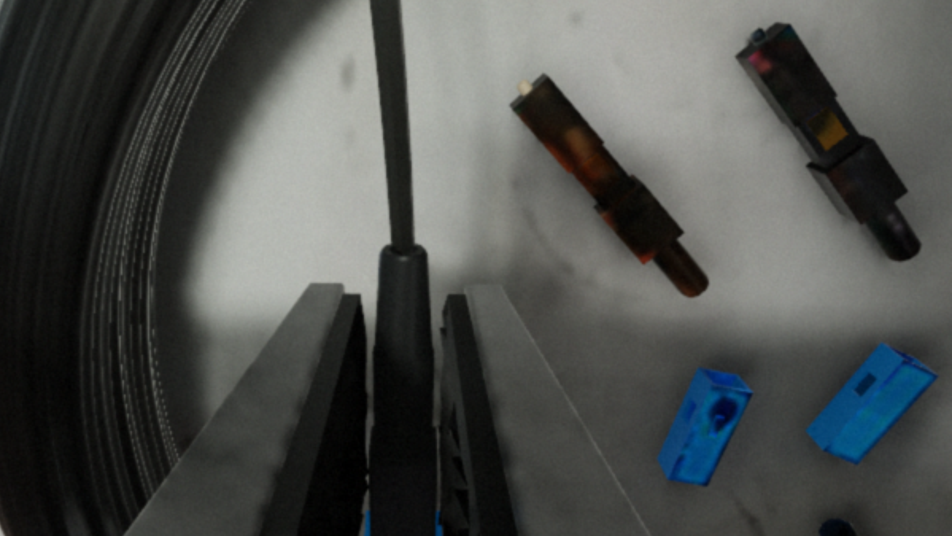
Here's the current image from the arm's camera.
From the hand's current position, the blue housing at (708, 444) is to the right.
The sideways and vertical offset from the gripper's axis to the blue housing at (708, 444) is 2.6 inches right and 1.7 inches down.
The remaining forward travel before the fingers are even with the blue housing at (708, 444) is 2.5 inches.
